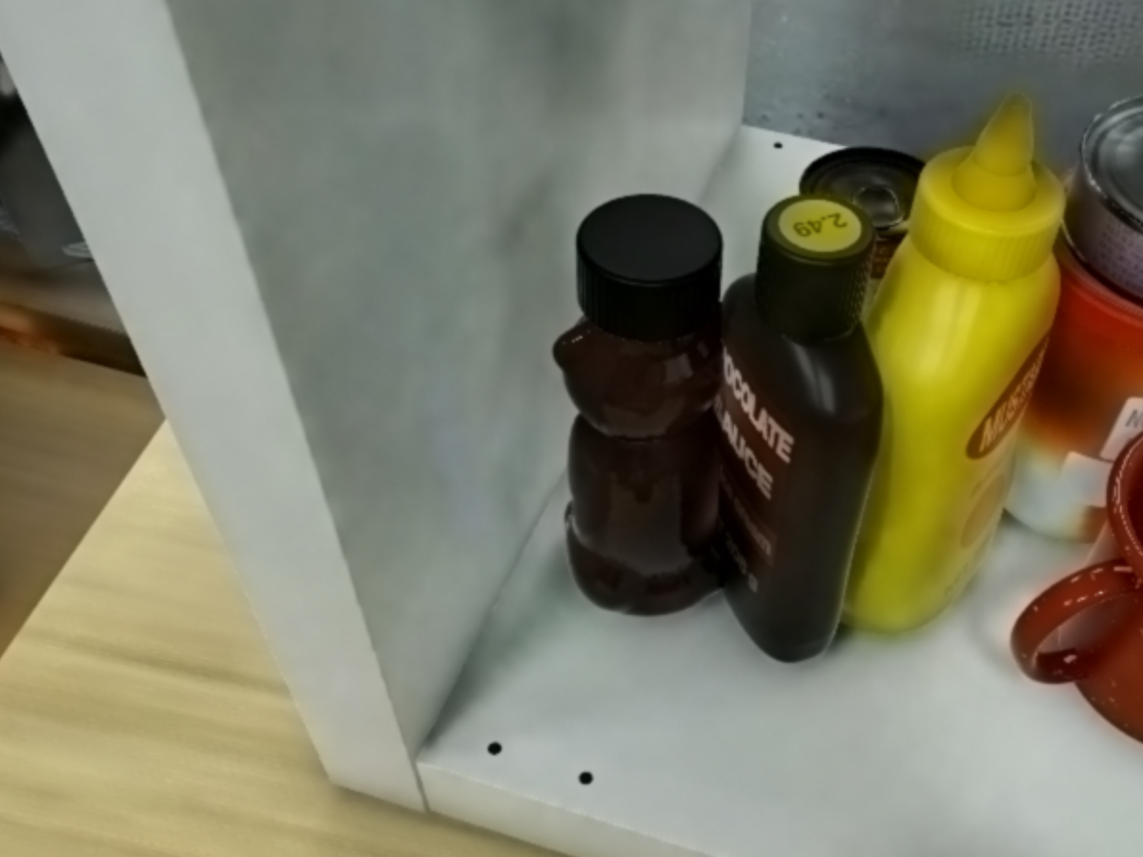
The real width of the honey bottle located at (650, 256) is roughly 4.1 cm.
The depth at the honey bottle located at (650, 256) is 30.7 cm.
